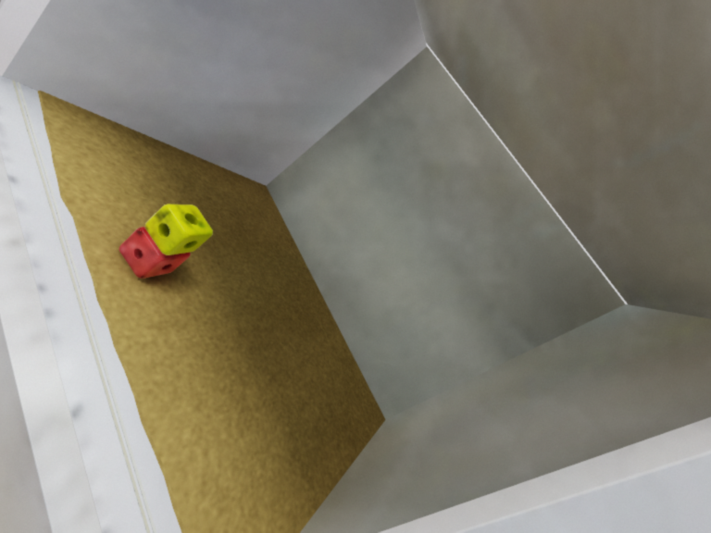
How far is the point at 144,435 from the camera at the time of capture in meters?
0.224

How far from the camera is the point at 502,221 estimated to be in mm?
415

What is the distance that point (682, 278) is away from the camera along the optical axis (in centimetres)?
21.3

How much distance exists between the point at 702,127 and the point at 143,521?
37.8 cm

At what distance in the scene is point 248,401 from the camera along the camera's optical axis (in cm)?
30.2

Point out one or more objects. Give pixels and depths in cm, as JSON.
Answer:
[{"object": "red block", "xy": [137, 252], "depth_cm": 28.1}]

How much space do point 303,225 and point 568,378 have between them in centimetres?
45.2

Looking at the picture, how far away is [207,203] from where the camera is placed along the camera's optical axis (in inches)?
16.74

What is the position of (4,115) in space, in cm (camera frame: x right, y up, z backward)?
(-29.4, 12.8, -27.6)

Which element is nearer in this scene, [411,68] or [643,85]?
[643,85]

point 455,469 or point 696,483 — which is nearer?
point 696,483

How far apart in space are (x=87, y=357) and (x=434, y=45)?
0.539 meters

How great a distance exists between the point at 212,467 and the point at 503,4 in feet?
1.379

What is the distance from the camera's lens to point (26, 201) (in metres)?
0.251

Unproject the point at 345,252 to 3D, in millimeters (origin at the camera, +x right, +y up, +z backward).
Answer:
(-13, 25, -519)

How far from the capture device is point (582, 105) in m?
0.202

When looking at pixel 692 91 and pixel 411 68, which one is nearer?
pixel 692 91

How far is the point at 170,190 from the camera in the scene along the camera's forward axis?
382 mm
